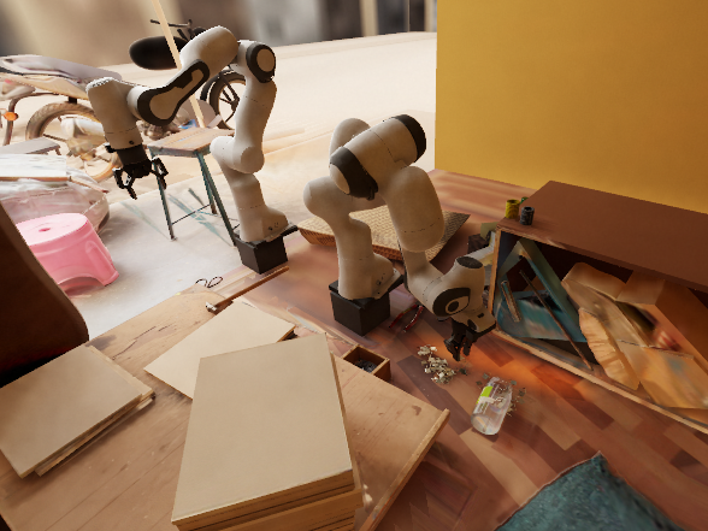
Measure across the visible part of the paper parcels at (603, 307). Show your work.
Real span: about 36.4 cm
Edges: (583, 262), (638, 384)
Span in pixels = sqrt((638 - 583)^2 + (384 - 262)^2) = 134 px
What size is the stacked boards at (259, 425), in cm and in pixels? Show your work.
Real span: about 25.0 cm
Edges: (185, 441), (340, 409)
Span in pixels = sqrt((340 - 185)^2 + (441 - 409)^2) = 158 px
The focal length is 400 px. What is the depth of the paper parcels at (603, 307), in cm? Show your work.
Depth = focal length * real span / span in pixels = 400 * 36.4 / 134 = 108.7 cm
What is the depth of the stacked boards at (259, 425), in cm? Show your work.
Depth = focal length * real span / span in pixels = 400 * 25.0 / 158 = 63.3 cm
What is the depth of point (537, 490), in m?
0.904
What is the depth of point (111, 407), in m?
0.938
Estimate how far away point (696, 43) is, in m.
1.628
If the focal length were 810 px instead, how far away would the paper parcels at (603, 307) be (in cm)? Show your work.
Depth = focal length * real span / span in pixels = 810 * 36.4 / 134 = 220.0 cm
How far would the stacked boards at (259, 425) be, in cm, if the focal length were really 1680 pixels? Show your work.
Depth = focal length * real span / span in pixels = 1680 * 25.0 / 158 = 265.8 cm
